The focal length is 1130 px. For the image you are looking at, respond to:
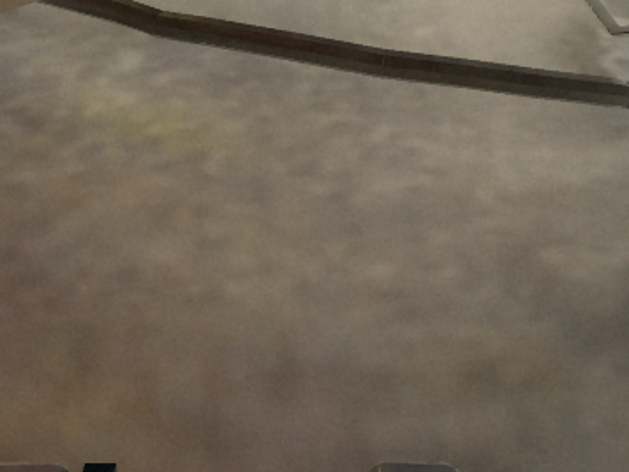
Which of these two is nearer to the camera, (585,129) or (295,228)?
(295,228)

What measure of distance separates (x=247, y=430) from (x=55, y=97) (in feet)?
0.27

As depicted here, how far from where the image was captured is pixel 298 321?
12.9 cm

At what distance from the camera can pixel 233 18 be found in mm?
201

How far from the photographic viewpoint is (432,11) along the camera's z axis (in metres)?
0.20

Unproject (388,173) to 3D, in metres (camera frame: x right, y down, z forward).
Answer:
(0.010, -0.009, 0.157)

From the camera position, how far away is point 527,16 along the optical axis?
20.3 cm

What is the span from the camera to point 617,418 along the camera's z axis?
11.6 cm

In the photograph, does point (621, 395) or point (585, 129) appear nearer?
point (621, 395)

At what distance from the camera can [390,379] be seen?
0.397ft

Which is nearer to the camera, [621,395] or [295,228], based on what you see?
[621,395]

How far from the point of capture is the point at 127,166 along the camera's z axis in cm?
15.8

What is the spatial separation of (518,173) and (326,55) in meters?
0.03

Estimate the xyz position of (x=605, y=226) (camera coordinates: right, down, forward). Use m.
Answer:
(0.038, -0.001, 0.146)

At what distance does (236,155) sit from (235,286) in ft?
0.10

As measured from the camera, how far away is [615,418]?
0.12 meters

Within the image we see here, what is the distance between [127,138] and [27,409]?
58 millimetres

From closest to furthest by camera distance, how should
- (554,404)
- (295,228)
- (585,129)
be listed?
(554,404) → (295,228) → (585,129)

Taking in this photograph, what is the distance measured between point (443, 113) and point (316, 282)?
48 mm

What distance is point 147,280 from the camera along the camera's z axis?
135 millimetres

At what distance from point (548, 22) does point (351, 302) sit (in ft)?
0.30

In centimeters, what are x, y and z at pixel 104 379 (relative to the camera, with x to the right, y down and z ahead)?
(-2.2, 1.5, 12.0)

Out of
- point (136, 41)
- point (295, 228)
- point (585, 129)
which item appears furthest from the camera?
point (136, 41)
